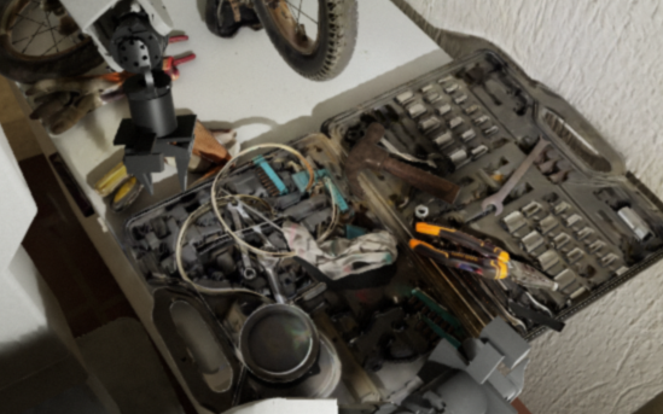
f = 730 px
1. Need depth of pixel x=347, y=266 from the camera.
99.1 centimetres
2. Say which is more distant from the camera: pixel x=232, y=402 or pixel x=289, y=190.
pixel x=289, y=190
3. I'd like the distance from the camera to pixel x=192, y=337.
100.2 centimetres
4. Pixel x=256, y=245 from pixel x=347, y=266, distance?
15.3 centimetres
